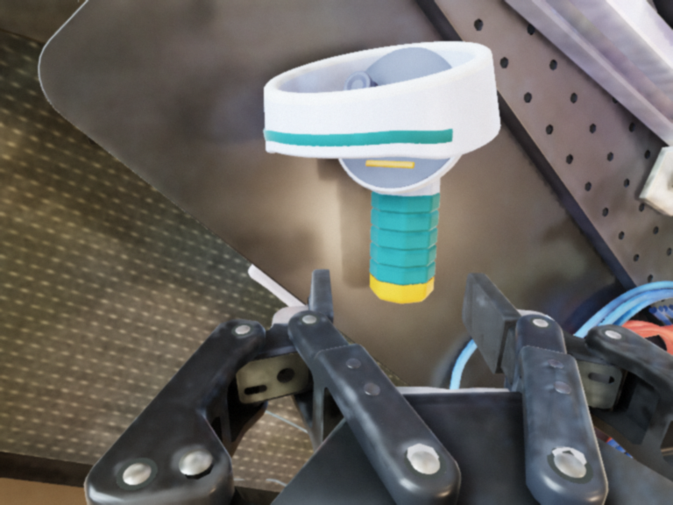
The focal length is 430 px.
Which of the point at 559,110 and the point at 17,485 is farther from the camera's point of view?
the point at 17,485

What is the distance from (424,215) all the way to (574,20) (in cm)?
13.9

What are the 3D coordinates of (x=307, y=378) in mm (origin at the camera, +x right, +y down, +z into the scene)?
(-9, 36, 123)

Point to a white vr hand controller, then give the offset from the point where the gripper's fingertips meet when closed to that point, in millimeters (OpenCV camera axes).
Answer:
(435, 92), offset (6, -65, -41)

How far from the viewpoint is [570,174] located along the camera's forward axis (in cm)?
26.6

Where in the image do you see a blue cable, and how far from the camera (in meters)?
(456,378), 0.268 meters

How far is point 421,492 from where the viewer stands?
0.219 ft

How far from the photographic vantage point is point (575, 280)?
0.302 m

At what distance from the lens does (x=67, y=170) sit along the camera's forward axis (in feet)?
2.471

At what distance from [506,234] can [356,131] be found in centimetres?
17.3

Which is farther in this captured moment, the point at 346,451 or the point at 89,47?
the point at 89,47

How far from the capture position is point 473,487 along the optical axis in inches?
2.92

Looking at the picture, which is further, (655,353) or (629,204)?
(629,204)

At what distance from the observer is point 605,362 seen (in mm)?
118

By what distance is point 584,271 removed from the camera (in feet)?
0.999

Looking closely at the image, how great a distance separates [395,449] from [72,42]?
0.630 ft

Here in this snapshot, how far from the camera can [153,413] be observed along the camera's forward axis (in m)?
0.086

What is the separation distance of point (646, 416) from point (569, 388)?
0.159 feet

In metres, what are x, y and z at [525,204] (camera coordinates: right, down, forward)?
(0.121, -0.031, 0.273)
